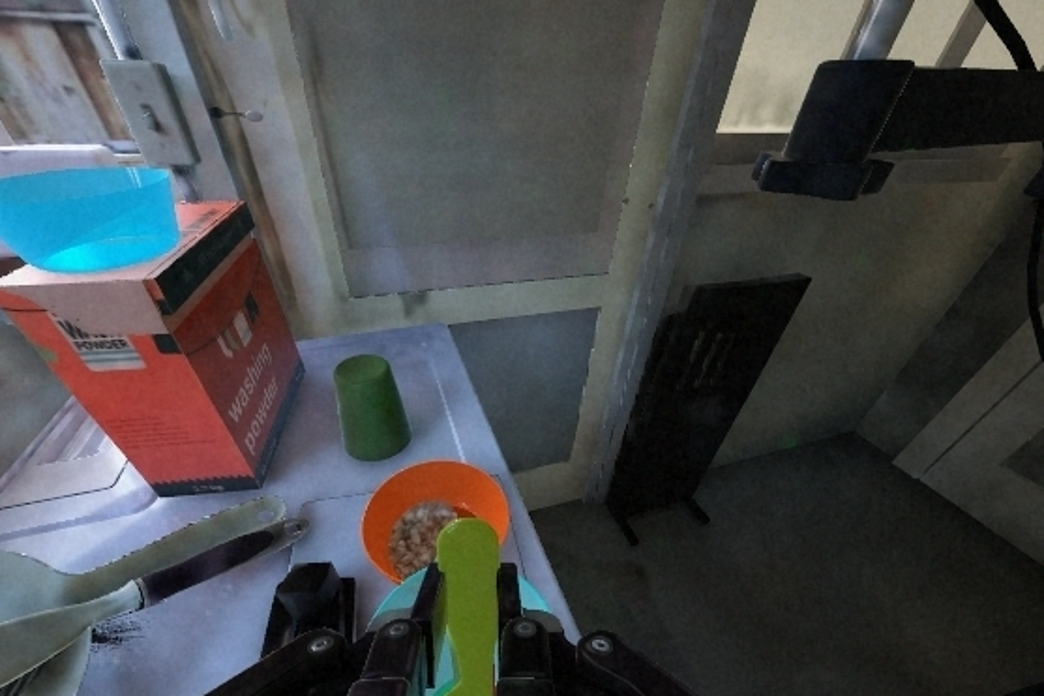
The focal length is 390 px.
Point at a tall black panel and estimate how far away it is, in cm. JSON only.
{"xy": [745, 332], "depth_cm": 102.8}
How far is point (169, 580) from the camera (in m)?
0.278
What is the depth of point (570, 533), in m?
1.402
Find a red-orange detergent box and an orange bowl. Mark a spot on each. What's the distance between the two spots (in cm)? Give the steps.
Red-orange detergent box: at (225, 381), depth ≈ 36.1 cm
Orange bowl: at (396, 501), depth ≈ 36.3 cm
Gap across the image ≈ 19.0 cm
Depth gap = 36.3 - 36.1 = 0.2 cm
Distance = √(gap across the image² + depth gap²) = √(19.0² + 0.2²) = 19.0 cm
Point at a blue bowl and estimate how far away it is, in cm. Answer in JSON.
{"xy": [57, 235], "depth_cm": 25.2}
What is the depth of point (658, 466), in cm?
130.4
